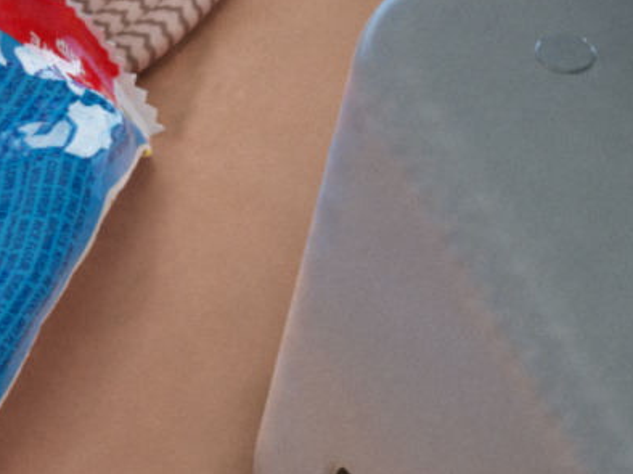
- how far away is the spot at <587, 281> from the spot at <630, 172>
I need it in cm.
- 2.0 cm.
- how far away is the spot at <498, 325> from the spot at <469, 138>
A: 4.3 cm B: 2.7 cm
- B
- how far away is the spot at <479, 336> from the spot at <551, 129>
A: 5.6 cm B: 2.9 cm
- B
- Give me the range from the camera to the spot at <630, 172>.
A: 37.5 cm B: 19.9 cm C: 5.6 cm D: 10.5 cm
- A
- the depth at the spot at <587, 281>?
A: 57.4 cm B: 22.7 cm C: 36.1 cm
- C
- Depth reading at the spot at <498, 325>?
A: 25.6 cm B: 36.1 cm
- B
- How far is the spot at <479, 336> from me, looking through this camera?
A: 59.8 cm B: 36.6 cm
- B
